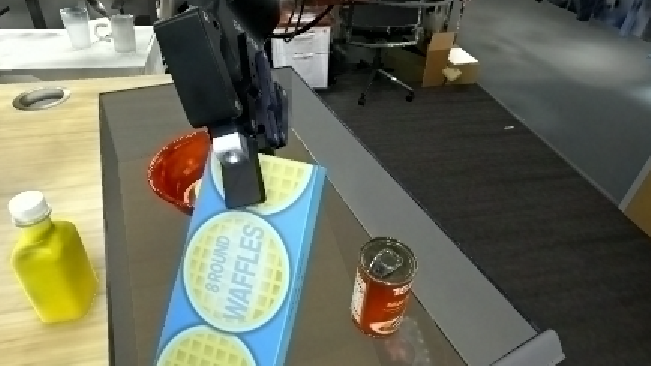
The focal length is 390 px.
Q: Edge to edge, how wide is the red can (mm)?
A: roughly 50 millimeters
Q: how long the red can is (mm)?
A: roughly 99 millimeters
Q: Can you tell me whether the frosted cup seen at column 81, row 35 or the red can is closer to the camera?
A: the red can
